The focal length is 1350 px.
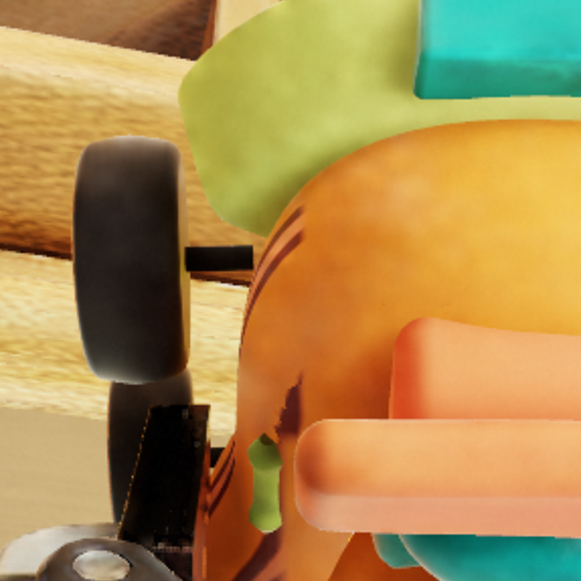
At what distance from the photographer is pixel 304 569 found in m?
0.141

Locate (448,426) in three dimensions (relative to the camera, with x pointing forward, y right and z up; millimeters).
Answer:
(105, 12, -11)

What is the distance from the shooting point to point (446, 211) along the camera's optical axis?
0.114 m

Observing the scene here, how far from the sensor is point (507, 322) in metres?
0.112

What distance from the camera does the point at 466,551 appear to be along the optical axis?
127 mm

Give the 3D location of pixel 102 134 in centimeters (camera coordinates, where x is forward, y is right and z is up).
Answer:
(27.3, -3.7, 3.1)

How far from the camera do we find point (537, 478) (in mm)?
103

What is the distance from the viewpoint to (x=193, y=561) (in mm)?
125

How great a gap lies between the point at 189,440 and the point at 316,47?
0.148 feet

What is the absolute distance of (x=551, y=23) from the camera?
4.75 inches

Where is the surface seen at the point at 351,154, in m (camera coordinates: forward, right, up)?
(0.125, 0.006, 0.012)

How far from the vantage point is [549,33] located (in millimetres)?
120

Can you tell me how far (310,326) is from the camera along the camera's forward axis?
0.388 ft
